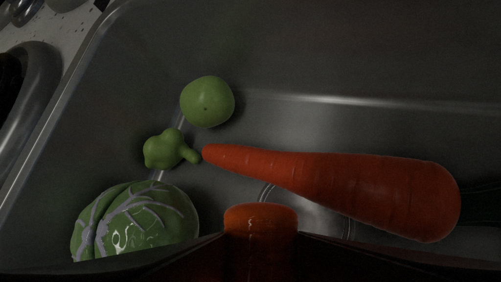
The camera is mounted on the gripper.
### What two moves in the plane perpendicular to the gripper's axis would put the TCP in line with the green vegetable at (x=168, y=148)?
6.0 cm to the left, 1.5 cm up.

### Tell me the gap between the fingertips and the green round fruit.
About 7.7 cm.

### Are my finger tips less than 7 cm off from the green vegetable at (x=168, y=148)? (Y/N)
N.

